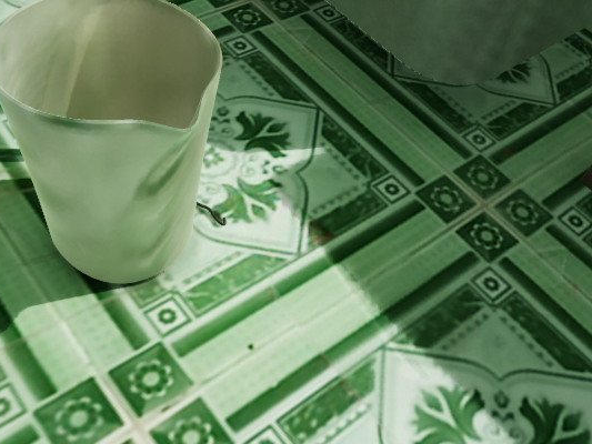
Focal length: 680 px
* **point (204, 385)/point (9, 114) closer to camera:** point (9, 114)
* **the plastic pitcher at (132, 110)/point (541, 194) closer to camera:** the plastic pitcher at (132, 110)
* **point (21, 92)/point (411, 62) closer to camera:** point (21, 92)
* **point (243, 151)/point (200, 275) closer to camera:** point (200, 275)
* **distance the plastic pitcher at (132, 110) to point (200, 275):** 11.8 centimeters
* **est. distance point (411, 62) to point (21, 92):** 28.3 centimeters
